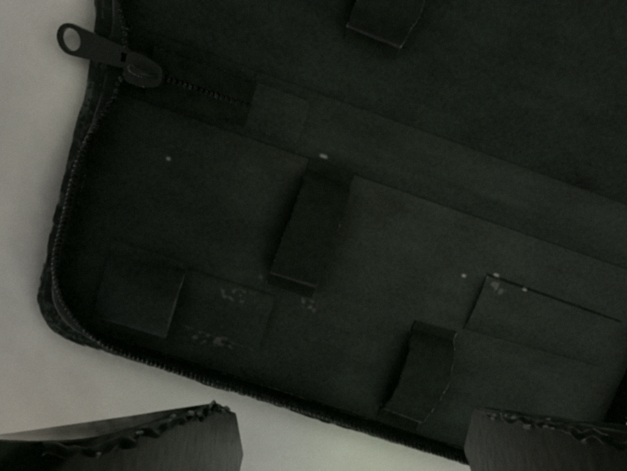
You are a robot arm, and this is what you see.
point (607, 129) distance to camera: 15.7 centimeters
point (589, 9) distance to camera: 13.7 centimeters
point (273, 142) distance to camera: 17.1 centimeters
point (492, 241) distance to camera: 18.0 centimeters
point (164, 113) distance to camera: 16.8 centimeters
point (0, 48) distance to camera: 16.7 centimeters
